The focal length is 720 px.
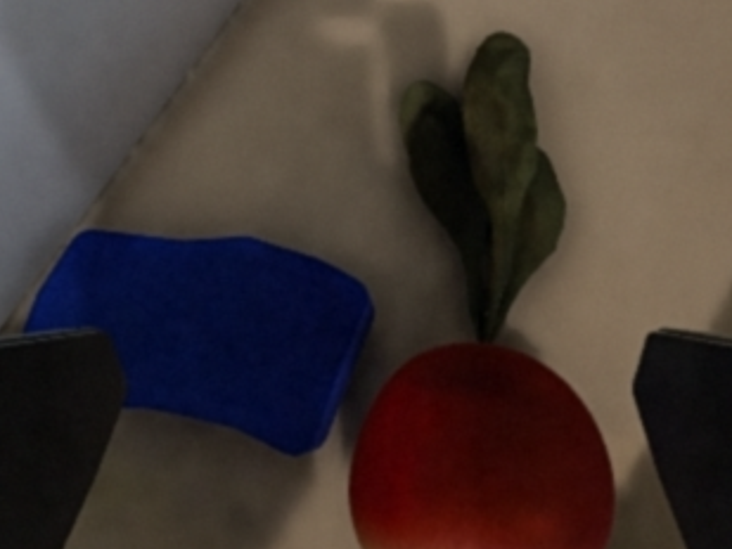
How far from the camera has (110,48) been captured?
0.248 m

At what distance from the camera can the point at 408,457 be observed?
0.199 m

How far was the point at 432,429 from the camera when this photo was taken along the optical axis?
198 mm

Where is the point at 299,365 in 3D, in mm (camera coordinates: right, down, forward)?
(-20, 29, 238)

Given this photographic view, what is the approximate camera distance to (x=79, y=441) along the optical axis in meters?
0.087

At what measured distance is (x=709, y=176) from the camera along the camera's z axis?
0.268 meters

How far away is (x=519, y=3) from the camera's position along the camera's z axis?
29.0 cm

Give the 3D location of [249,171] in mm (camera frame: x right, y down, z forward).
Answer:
(-45, -42, 288)

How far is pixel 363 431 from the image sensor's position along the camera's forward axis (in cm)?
21.8

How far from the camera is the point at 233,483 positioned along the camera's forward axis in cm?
26.5

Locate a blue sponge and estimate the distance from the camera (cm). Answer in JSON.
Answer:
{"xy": [261, 360], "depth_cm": 24.0}
